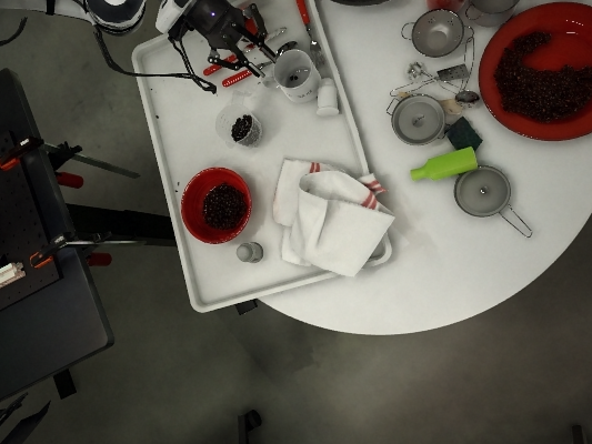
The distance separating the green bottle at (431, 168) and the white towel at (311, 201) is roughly 23.9 centimeters.
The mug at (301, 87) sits 94.4 centimeters from the camera.
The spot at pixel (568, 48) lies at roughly 91.7 centimeters from the camera.
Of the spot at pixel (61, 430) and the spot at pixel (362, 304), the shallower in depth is the spot at pixel (362, 304).
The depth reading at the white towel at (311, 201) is 92.1 centimeters.
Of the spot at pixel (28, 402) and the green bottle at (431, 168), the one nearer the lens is the green bottle at (431, 168).
